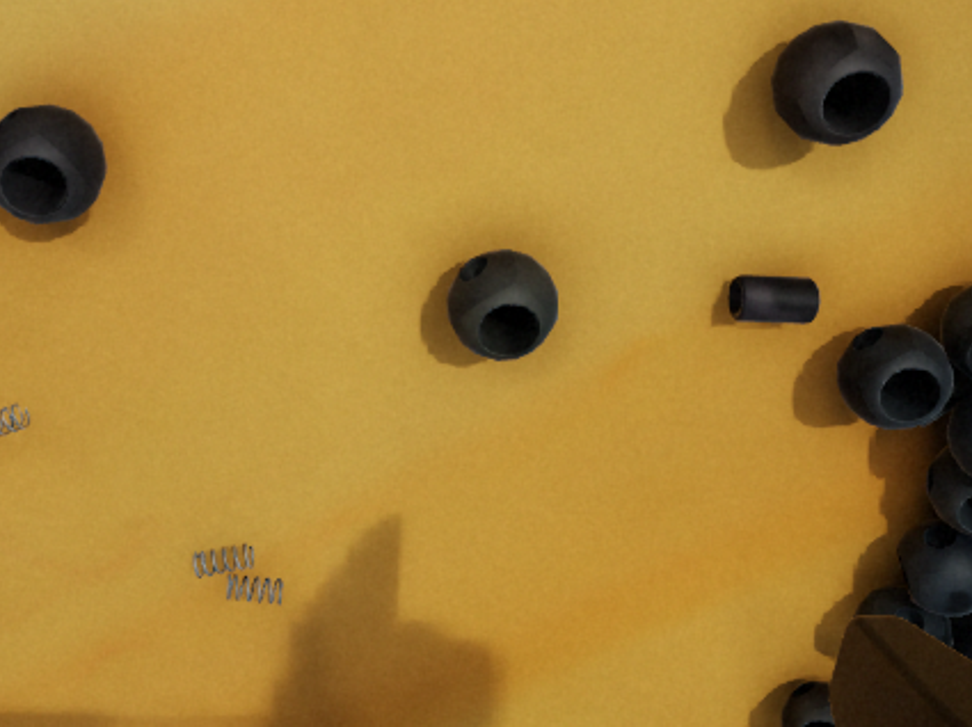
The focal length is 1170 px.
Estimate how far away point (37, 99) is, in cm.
17.9
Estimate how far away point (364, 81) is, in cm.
17.9
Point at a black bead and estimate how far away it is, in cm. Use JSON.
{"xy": [69, 170], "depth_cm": 16.8}
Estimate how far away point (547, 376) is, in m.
0.21
